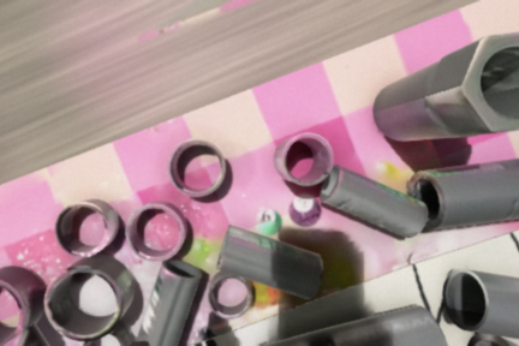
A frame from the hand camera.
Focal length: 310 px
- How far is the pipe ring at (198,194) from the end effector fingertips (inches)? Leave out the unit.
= 2.8
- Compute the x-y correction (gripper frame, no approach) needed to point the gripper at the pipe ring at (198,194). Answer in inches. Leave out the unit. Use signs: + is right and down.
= (-0.5, -0.9)
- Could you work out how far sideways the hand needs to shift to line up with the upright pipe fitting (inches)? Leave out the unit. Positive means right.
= 2.9
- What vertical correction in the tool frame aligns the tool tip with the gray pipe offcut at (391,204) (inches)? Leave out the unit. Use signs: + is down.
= -0.8
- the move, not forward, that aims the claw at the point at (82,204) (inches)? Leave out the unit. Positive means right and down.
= (-2.7, -0.7)
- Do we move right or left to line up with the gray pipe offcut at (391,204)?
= right
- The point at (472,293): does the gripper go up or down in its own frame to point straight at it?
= down
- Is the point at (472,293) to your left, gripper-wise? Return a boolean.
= False
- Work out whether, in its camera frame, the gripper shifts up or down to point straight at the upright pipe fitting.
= up
